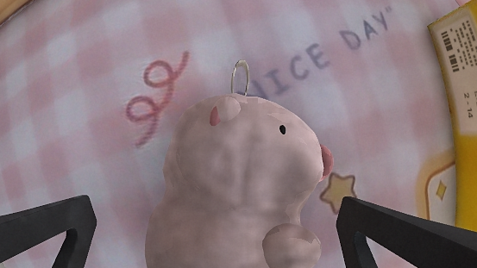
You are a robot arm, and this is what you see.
How distant is point (468, 79) from the gripper fingertips? No need to be exact. Answer: 19 centimeters
How far is point (476, 203) from my fingertips? No need to be exact. Answer: 19 centimeters
